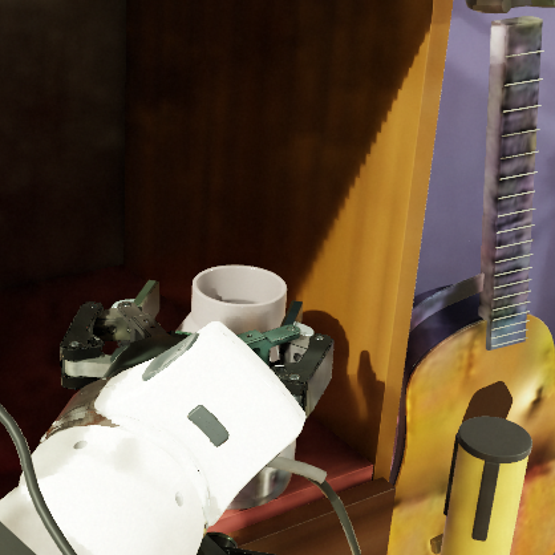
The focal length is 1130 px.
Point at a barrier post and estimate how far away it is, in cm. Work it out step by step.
Pixel: (490, 509)
Edges: (446, 491), (519, 503)
Span in the image = √((519 - 446)² + (503 - 491)²) = 74 px
Actual span ≈ 6.7 cm
Depth = focal length × actual span / span in the image = 1130 × 6.7 / 74 = 102.3 cm
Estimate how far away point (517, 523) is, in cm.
143.5
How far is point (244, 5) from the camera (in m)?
0.82
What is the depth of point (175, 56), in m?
0.92
